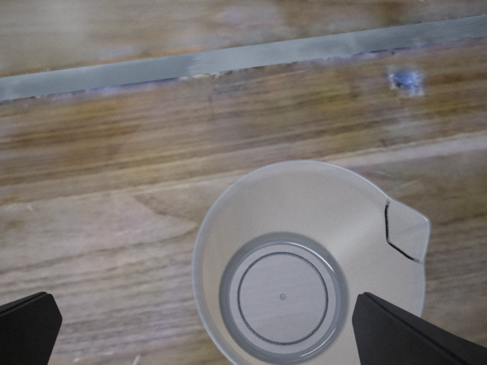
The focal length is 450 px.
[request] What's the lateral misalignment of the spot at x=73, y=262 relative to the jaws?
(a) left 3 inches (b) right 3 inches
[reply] a
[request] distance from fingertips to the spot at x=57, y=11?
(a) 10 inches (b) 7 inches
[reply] a
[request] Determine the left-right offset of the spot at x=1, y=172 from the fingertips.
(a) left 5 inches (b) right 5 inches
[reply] a
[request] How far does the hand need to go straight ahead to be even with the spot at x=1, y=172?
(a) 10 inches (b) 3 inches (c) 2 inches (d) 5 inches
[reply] d
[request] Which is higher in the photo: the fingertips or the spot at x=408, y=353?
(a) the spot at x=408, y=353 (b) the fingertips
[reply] b
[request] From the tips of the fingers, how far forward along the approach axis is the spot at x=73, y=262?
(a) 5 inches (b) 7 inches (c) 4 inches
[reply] c
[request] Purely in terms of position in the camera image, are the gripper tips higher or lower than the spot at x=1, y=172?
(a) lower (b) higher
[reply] a
